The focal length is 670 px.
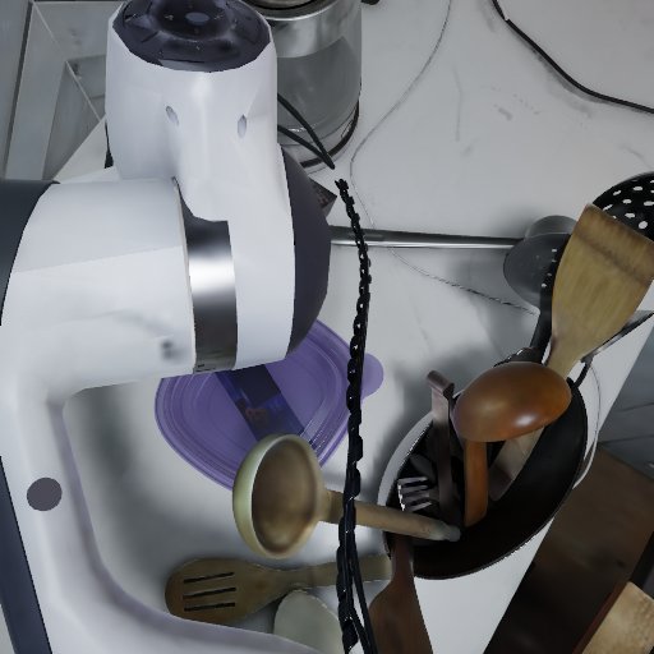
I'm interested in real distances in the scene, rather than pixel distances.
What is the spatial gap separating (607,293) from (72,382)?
1.055ft

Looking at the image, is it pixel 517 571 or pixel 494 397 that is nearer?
pixel 494 397

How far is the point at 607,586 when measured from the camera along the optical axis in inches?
59.97

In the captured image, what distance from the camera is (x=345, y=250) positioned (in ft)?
2.372

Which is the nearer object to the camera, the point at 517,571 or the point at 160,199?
the point at 160,199

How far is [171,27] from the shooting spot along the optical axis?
29.1cm

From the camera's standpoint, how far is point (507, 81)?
0.778 m

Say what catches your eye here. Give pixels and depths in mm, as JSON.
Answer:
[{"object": "flat wooden spatula", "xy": [604, 250], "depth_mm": 413}, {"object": "light brown ladle", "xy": [270, 514], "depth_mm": 392}, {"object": "wooden spoon", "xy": [257, 590], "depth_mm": 630}, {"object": "brown serving spoon", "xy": [519, 395], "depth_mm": 415}]

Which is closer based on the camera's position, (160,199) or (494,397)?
(160,199)

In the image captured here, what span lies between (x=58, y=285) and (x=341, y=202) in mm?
499

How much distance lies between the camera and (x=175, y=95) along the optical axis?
0.285m

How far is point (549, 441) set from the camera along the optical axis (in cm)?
60.5

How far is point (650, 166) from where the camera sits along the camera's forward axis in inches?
29.84

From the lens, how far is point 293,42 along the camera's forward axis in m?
0.538

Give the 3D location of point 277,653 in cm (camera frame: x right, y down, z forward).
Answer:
(-2.1, 13.9, 28.4)

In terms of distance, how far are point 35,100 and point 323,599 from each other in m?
0.551

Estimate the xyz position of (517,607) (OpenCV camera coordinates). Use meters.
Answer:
(0.431, 0.633, 1.507)

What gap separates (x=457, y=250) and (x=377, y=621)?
423 mm
